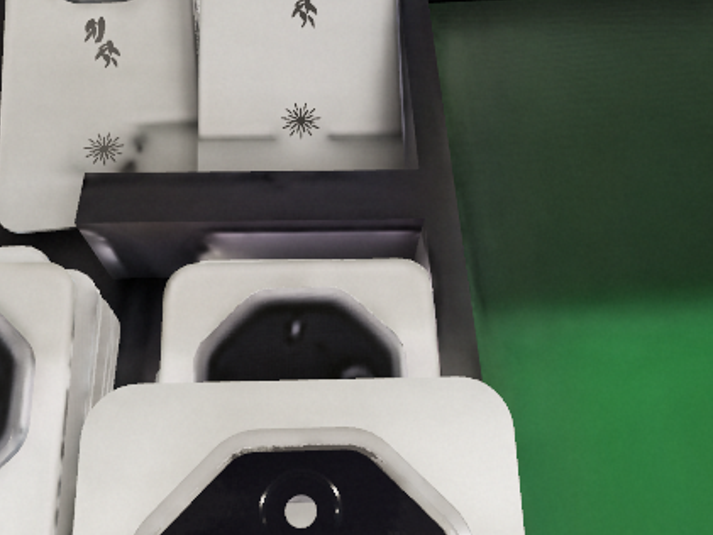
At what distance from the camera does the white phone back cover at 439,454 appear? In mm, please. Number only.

98

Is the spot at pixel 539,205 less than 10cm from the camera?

nope

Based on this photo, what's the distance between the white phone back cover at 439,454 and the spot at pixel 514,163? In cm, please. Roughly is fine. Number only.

18

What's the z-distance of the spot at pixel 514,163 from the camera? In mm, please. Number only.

255

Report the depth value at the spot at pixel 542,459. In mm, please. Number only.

192

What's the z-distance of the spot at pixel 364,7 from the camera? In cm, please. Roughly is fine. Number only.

23

